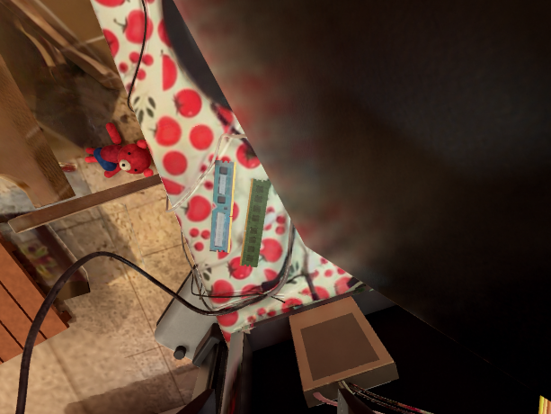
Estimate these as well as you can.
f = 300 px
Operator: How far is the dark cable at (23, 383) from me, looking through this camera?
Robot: Somewhere near 12.3in.
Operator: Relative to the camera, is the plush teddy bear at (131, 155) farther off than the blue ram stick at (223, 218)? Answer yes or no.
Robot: yes
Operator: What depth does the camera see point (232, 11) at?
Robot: The camera is 4.8in from point (232, 11).
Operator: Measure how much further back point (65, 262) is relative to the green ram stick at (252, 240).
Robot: Estimated 29.3in.
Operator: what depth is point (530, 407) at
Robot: Its depth is about 10.4in.
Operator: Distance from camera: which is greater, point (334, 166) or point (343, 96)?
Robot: Point (334, 166), I'd say.
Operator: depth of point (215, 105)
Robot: 15.9in.
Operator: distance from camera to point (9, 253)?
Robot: About 44.2in.
